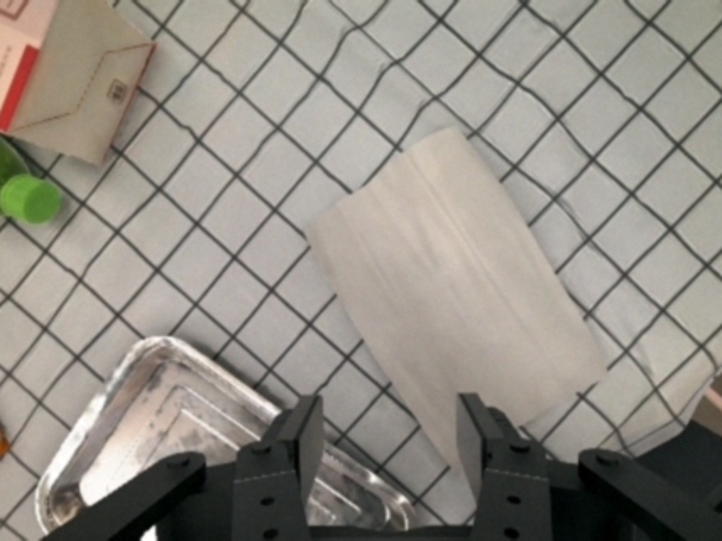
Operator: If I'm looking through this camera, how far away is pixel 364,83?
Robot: approximately 306 millimeters
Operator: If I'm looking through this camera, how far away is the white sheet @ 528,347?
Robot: approximately 306 millimeters
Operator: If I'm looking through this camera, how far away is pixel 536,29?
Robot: approximately 295 millimeters
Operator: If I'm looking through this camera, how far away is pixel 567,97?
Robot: approximately 296 millimeters
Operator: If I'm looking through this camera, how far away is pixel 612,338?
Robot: approximately 303 millimeters
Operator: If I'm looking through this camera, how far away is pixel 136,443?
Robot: approximately 332 millimeters
